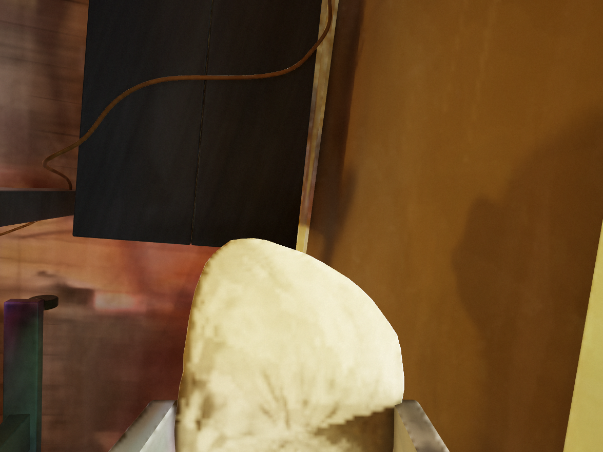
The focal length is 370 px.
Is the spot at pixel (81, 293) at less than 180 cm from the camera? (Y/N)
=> Y
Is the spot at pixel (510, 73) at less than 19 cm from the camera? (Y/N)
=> N
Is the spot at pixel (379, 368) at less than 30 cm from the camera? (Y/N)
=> Y
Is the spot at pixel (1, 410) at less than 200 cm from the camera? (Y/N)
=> Y
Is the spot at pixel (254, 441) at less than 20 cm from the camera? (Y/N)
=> Y
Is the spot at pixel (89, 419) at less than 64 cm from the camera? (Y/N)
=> N
